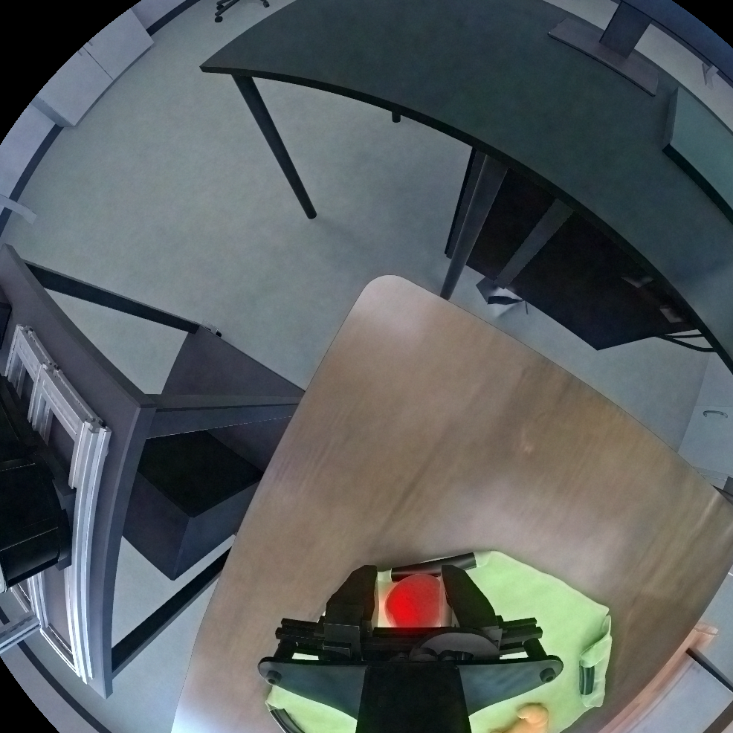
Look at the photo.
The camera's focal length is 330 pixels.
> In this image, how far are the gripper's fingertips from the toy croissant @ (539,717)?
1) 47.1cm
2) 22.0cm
2
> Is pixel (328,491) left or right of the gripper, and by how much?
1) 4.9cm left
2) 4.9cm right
1
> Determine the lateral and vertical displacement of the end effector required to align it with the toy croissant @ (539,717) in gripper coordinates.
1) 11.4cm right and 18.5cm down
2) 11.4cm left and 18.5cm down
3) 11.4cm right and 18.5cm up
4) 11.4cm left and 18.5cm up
1
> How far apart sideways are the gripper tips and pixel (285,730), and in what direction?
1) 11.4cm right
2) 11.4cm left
2
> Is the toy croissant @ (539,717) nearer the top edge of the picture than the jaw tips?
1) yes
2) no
2
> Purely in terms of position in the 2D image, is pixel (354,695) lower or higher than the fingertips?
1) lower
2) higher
1
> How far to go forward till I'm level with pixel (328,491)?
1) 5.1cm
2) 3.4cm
1
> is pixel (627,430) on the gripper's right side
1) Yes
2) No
1
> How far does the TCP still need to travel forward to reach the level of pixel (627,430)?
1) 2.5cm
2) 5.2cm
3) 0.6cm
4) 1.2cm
2
